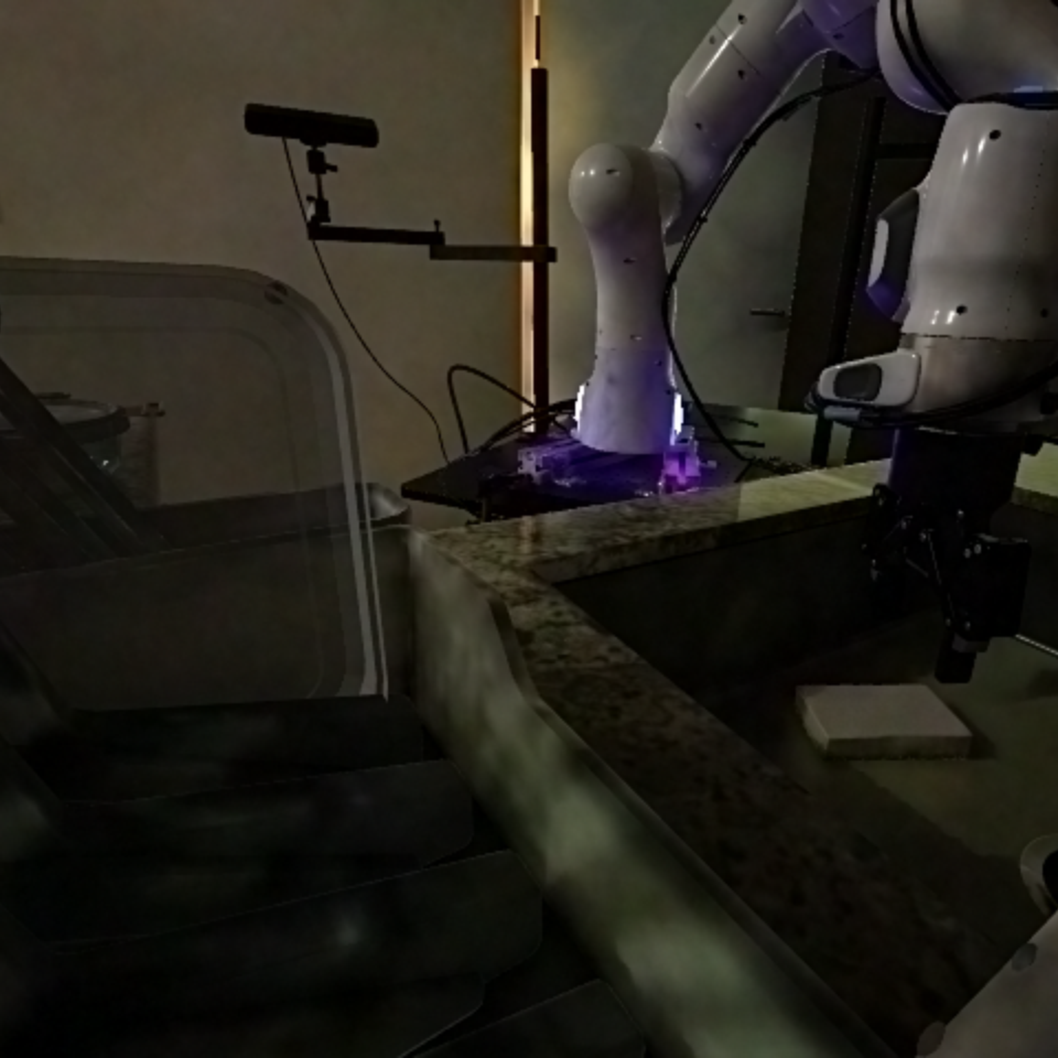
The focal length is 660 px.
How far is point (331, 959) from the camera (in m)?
0.123
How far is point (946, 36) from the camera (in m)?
0.503
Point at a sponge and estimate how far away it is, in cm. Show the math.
Position in the image: (900, 717)
Edges: (802, 722), (962, 722)
Size in pixels = 962 - 802 = 160 px
Actual size: about 12.0 cm
Depth = focal length * actual size / size in pixels = 660 * 12.0 / 160 = 49.5 cm
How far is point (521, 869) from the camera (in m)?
0.156
